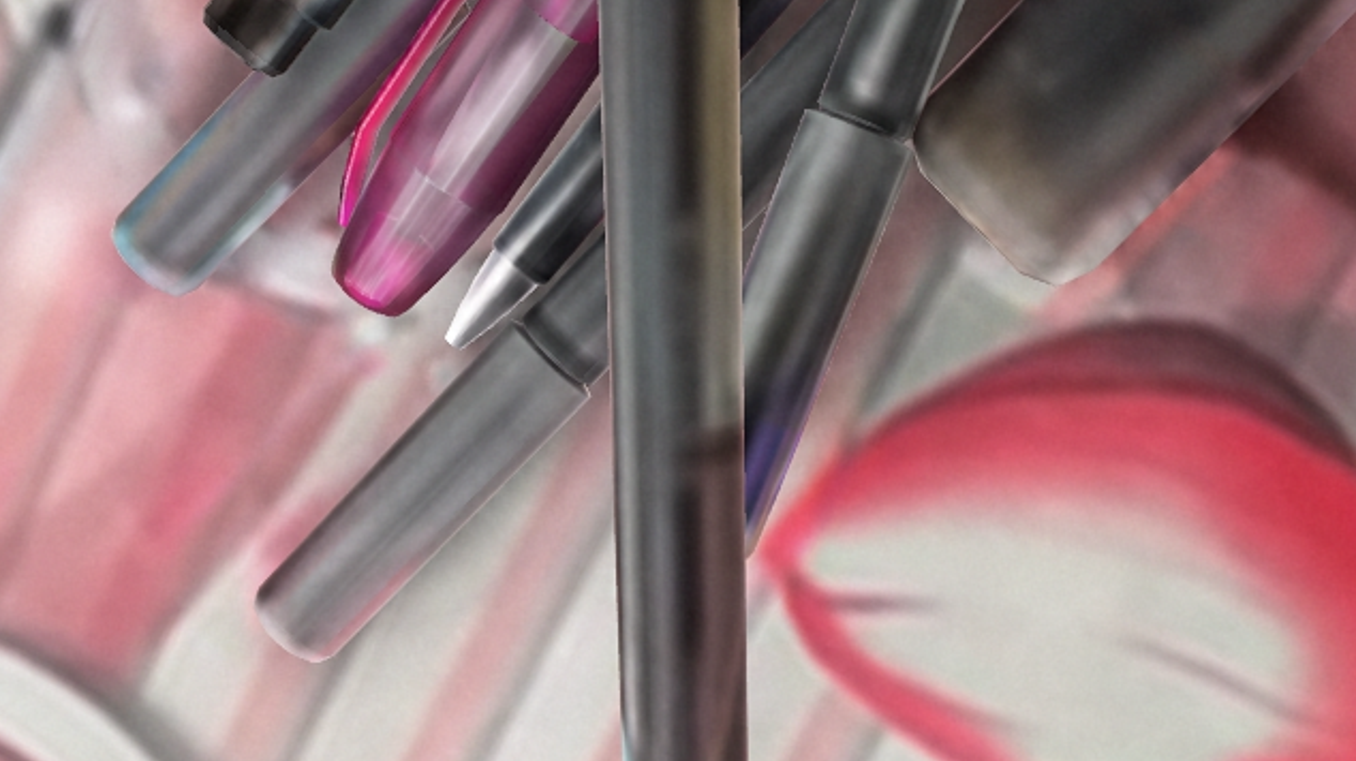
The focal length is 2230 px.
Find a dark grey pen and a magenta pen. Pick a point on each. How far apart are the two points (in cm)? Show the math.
Dark grey pen: at (332, 580), depth ~ 21.0 cm
Magenta pen: at (512, 95), depth ~ 19.7 cm
Offset across the image ~ 4.6 cm
Depth offset = 21.0 - 19.7 = 1.3 cm
Straight-line distance = sqrt(offset across the image**2 + depth offset**2) = sqrt(4.6**2 + 1.3**2) = 4.8 cm
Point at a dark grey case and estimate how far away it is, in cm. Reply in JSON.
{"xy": [1046, 95], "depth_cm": 20.1}
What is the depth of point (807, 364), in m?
0.198
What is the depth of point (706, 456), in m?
0.152
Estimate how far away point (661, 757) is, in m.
0.159
